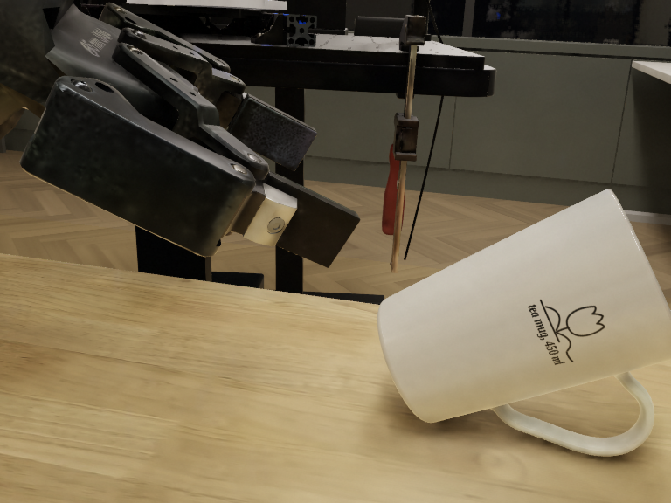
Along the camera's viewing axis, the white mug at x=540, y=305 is 313 mm out.
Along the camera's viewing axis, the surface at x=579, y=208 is 328 mm out.
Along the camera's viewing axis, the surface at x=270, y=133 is 314 mm out.
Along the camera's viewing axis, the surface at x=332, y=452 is 343 mm out.
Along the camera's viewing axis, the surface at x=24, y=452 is 333 mm out.
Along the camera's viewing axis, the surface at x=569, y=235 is 317 mm out.
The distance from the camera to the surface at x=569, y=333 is 310 mm.
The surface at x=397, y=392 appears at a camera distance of 401 mm.
